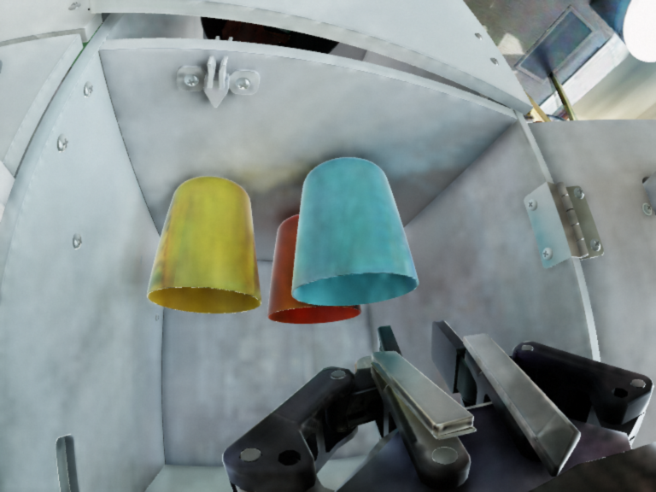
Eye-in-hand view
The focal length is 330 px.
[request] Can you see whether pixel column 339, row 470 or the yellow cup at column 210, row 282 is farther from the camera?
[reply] pixel column 339, row 470
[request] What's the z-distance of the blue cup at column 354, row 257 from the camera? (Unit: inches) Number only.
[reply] 6.6
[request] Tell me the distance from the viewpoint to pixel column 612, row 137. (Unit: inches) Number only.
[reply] 6.5
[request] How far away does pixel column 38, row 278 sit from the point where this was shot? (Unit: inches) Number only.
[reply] 3.5
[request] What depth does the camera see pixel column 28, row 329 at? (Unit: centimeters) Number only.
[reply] 8.0
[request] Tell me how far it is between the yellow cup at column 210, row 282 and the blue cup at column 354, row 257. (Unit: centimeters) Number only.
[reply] 8.0
